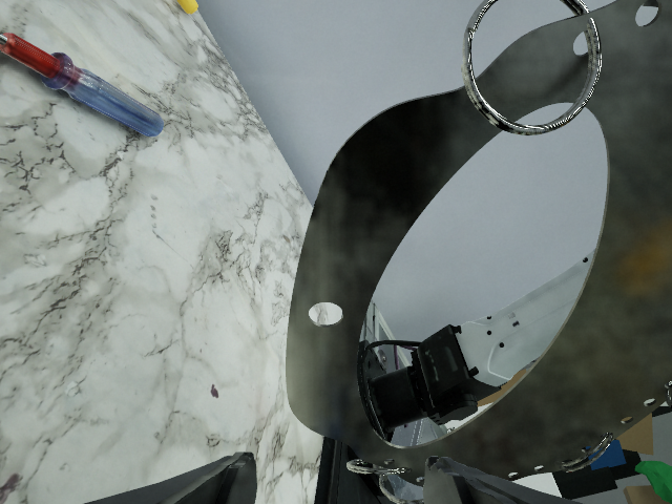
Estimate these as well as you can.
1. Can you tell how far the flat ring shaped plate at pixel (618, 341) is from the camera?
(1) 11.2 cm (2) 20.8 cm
(1)
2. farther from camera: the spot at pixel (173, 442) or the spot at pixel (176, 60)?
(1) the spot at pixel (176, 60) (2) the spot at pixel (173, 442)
(1)
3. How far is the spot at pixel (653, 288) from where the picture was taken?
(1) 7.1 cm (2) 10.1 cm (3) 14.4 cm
(2)
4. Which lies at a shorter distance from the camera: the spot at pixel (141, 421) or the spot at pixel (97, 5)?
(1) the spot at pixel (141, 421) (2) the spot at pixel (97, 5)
(1)
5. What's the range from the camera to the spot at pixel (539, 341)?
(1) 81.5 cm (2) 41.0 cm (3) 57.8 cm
(2)
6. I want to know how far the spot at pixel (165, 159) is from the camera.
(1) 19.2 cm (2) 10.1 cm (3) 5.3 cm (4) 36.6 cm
(4)
